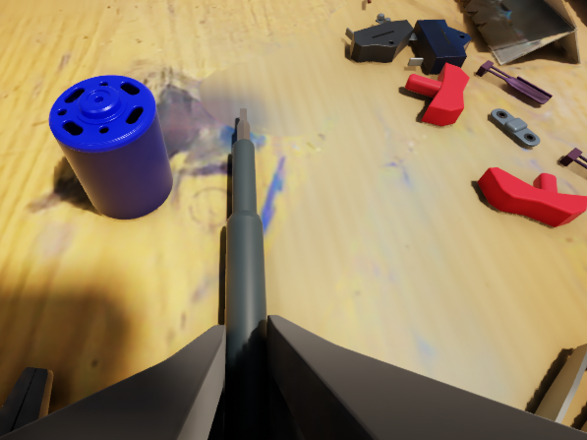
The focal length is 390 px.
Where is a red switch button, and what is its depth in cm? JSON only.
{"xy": [531, 202], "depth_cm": 11.3}
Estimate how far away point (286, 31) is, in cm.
17.6
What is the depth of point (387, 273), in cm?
10.9
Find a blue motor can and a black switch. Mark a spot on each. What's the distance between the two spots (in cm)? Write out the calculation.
Blue motor can: pixel (129, 177), depth ≈ 10.3 cm
Black switch: pixel (370, 45), depth ≈ 15.5 cm
Offset in the image plane ≈ 9.8 cm
Depth offset = 15.5 - 10.3 = 5.2 cm
Total distance = √(offset in the image plane² + depth offset²) = √(9.8² + 5.2²) = 11.1 cm
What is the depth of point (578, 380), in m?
0.085
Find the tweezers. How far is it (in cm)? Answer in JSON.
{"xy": [564, 384], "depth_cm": 8.7}
